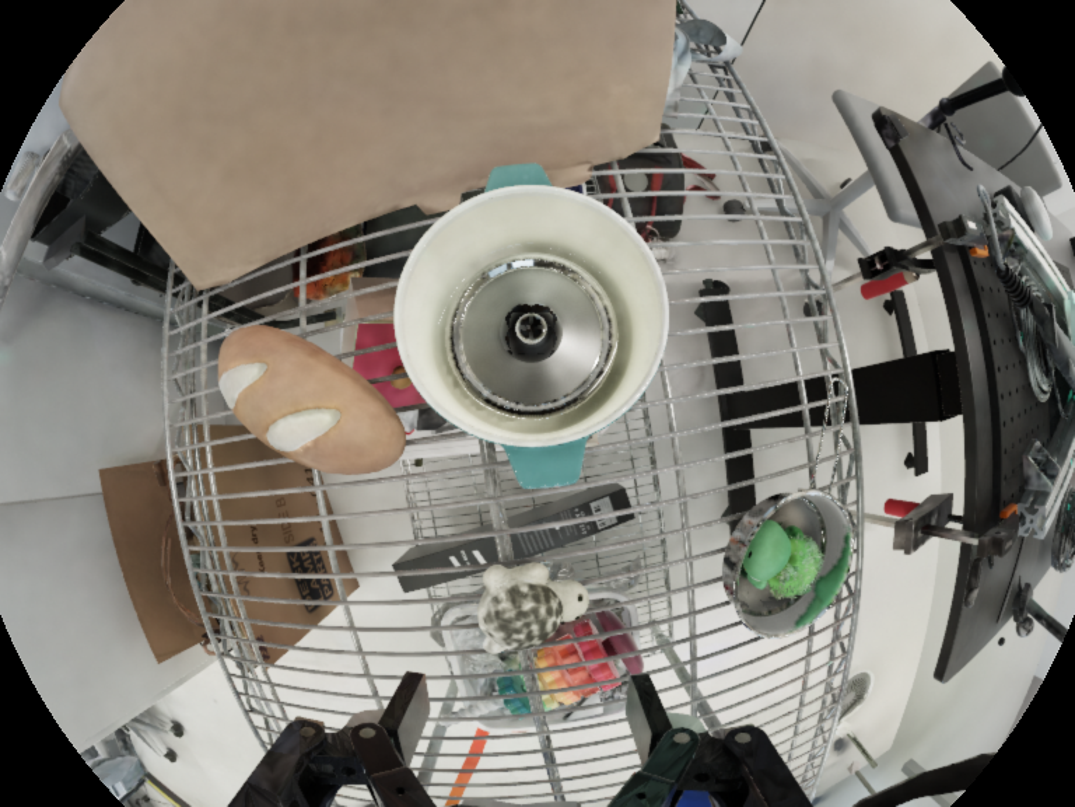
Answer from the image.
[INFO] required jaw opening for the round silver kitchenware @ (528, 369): 10 centimetres
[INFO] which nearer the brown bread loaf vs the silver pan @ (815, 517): The brown bread loaf
